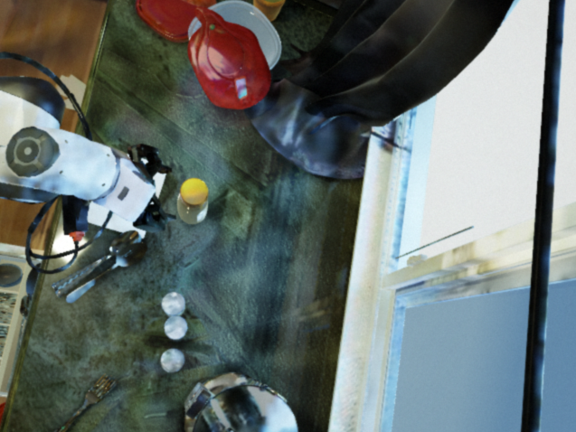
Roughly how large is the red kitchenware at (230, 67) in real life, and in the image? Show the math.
Real size: about 22.2 cm
Endpoints: (206, 8), (247, 107)
Apparent size = sqrt((247 - 206)^2 + (107 - 8)^2) = 107 px
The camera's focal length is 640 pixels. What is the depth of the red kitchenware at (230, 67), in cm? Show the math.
Distance = focal length * real size / apparent size = 640 * 22.2 / 107 = 132.8 cm
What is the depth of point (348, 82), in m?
1.384
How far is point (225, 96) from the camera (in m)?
1.363
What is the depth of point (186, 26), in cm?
144.6
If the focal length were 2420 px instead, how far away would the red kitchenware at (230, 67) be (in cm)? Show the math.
Distance = focal length * real size / apparent size = 2420 * 22.2 / 107 = 502.1 cm
